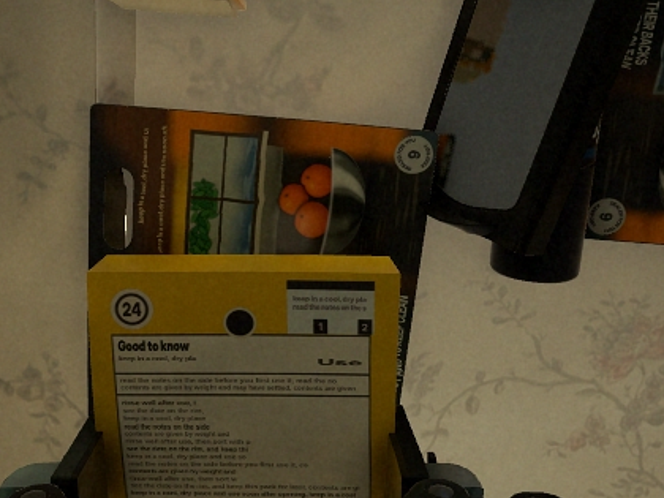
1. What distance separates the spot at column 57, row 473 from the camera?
13.7 cm
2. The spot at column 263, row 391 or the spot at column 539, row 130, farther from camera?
the spot at column 539, row 130
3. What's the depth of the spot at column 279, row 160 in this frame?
22.6 cm
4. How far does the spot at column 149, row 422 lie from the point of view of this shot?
15.5 cm
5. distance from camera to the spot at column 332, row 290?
15.0 cm
